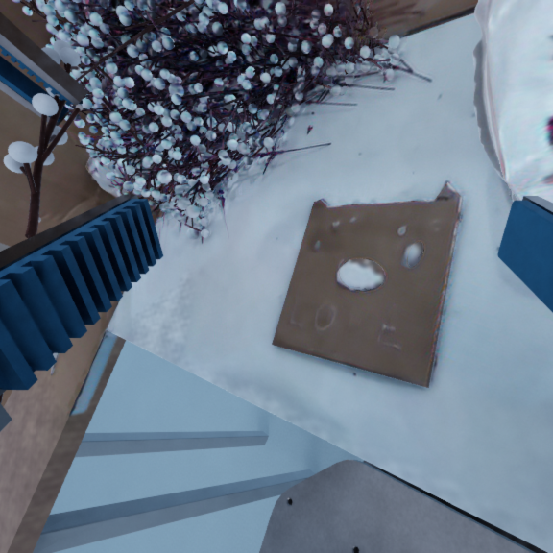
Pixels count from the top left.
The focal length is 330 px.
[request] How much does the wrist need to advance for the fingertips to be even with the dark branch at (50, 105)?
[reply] About 107 mm.
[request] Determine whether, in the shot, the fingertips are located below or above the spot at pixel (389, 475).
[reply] Above.
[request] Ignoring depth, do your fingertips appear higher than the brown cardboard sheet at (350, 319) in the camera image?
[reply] Yes.
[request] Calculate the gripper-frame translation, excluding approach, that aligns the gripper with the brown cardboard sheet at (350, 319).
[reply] 17 mm right, 131 mm down.
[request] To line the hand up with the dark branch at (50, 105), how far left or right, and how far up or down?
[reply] 145 mm left, 24 mm up.
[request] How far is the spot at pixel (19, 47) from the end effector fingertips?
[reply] About 220 mm.
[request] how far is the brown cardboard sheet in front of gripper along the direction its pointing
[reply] About 133 mm.
